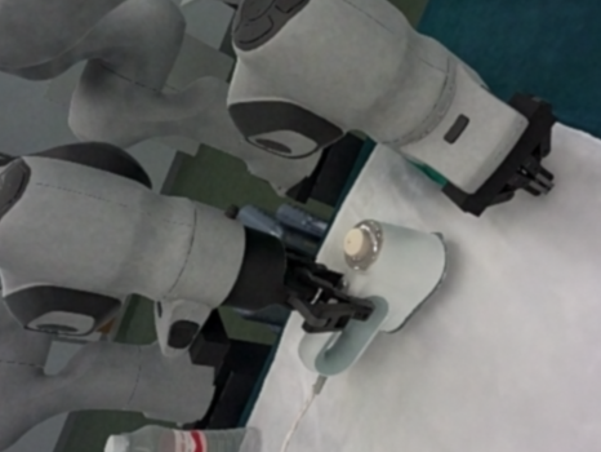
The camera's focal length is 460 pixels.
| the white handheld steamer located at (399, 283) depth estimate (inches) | 19.0 |
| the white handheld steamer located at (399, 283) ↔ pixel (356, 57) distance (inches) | 10.8 |
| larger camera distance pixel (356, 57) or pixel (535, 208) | pixel (535, 208) |
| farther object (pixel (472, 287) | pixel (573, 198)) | pixel (472, 287) |
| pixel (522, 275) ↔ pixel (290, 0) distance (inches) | 14.0 |
